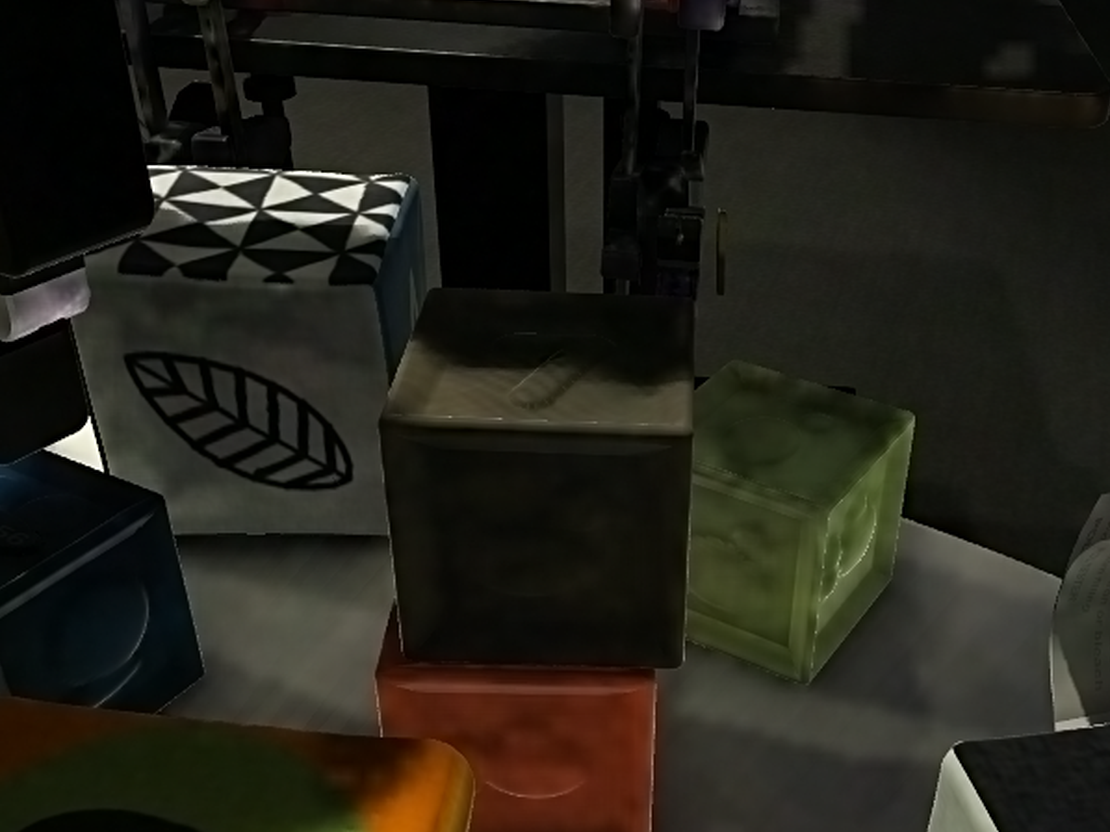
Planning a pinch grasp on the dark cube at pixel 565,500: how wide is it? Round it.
5 centimetres.

